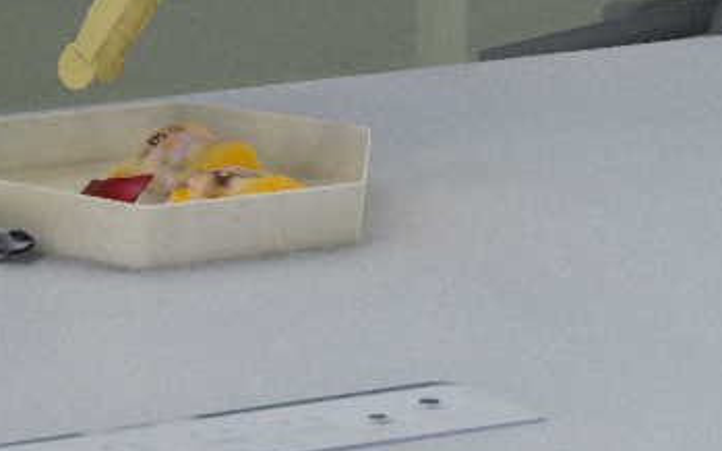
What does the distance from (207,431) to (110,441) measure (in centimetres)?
4.4

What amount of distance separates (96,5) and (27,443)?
1.310 ft

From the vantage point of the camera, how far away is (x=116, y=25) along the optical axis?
2626 millimetres

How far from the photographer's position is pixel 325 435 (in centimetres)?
229.8

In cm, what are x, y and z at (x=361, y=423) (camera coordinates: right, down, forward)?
(0.0, 8.4, 231.8)

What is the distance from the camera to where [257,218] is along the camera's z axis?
2598mm

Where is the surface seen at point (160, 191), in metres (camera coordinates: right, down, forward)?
(-0.101, -0.017, 2.723)

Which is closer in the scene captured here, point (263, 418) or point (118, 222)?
point (263, 418)

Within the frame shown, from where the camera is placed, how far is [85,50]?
2639 mm

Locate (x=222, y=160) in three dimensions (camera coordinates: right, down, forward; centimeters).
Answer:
(-6.9, -3.3, 271.0)

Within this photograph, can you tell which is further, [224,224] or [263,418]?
[224,224]

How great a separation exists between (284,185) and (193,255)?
7.9cm

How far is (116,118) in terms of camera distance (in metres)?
2.77

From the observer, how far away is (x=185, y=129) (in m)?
2.73

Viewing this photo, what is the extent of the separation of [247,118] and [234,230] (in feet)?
0.60

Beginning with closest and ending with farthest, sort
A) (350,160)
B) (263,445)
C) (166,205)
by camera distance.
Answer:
(263,445) → (166,205) → (350,160)

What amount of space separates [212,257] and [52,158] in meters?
0.19

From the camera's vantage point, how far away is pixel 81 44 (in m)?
2.64

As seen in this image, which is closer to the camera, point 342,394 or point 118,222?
point 342,394

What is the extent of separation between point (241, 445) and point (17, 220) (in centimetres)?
36.3

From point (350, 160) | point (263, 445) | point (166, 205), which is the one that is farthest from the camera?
point (350, 160)

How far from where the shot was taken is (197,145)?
2720 millimetres

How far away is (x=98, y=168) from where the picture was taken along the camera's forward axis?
277.0 cm
